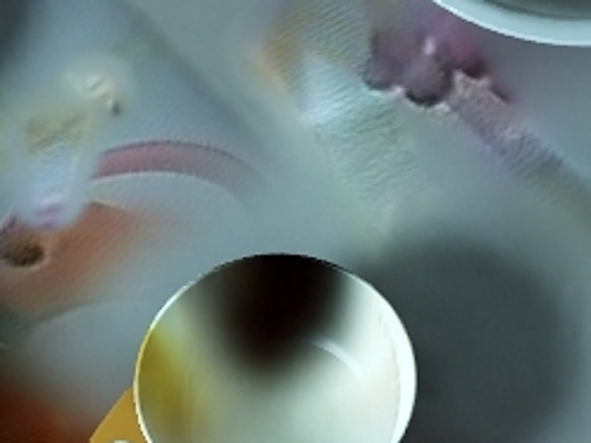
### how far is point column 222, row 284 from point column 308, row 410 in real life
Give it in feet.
I get 0.2 feet.

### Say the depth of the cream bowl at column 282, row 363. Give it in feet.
I'd say 6.7 feet.

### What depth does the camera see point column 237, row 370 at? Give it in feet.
6.7 feet or so.

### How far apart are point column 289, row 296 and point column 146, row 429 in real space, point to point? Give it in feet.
Looks like 0.3 feet.

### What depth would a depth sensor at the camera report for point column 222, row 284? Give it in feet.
The camera is 6.7 feet from point column 222, row 284.

